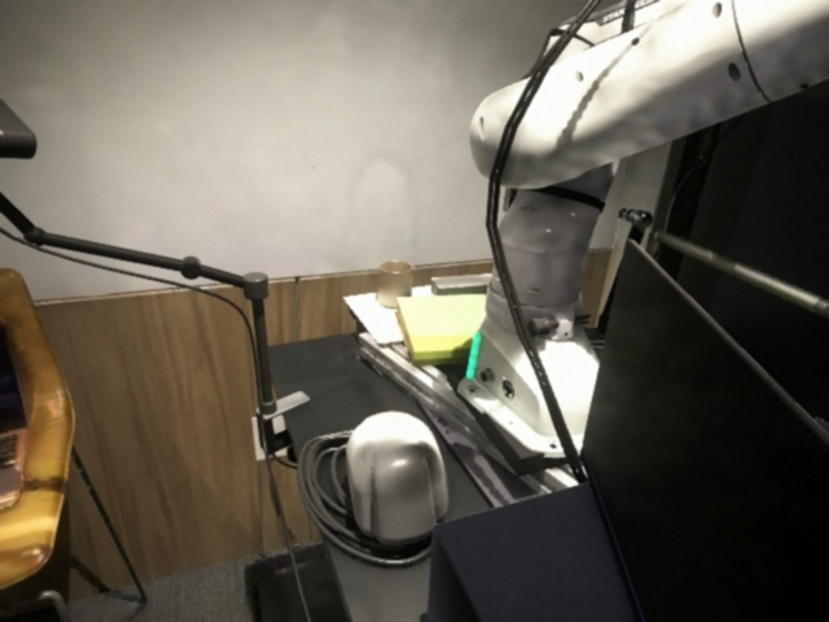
**Find which of the cable coil at (307,481) and the small white board at (362,306) lies farther from the camera.**
Farther: the small white board

**the white rounded block at (390,509), width
Answer in inches. Roughly is fine.**
roughly 4 inches

**How big is the white rounded block at (390,509) along its longest side? Answer in inches. Roughly is fine.**
Around 6 inches long.

